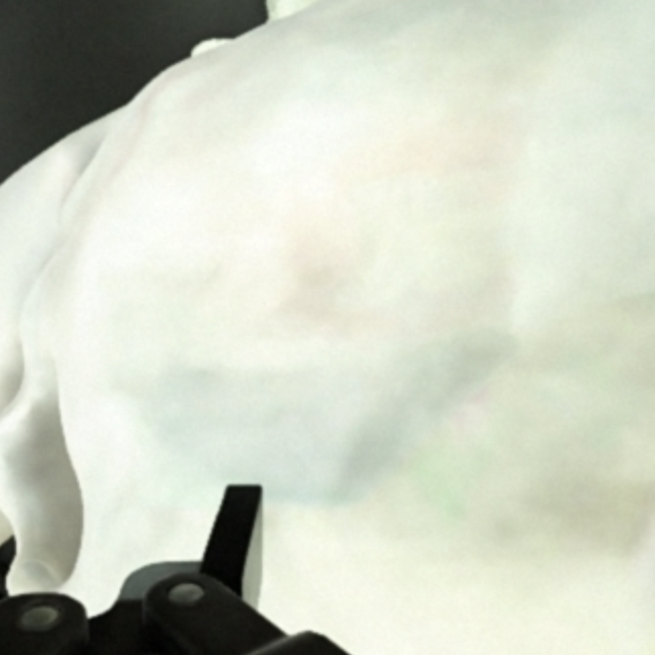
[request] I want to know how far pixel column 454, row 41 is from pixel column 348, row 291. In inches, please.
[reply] Somewhere around 2.7 in.
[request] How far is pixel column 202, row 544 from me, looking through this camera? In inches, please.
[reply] It's roughly 7.5 in from the lens.
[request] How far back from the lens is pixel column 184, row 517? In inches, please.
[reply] About 7.6 in from the camera.
